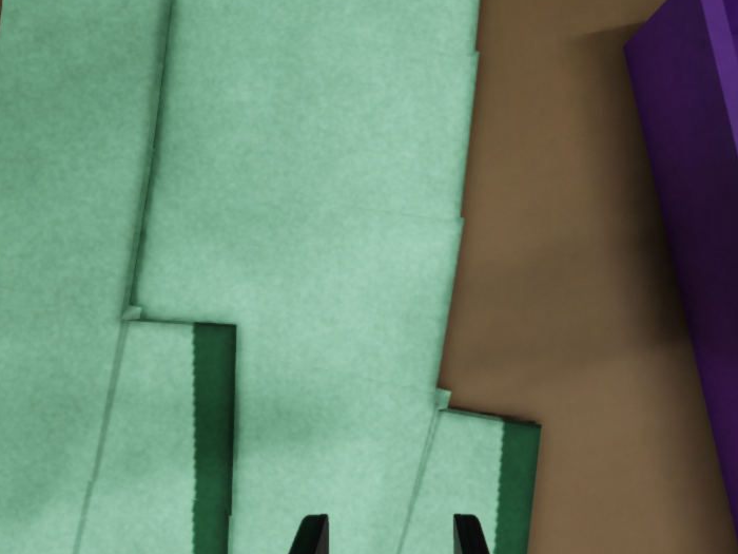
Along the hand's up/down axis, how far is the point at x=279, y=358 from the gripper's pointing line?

up by 1.3 inches

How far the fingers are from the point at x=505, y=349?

3.8 inches

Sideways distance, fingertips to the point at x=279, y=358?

left by 2.2 inches

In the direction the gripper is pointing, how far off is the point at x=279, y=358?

2.6 inches

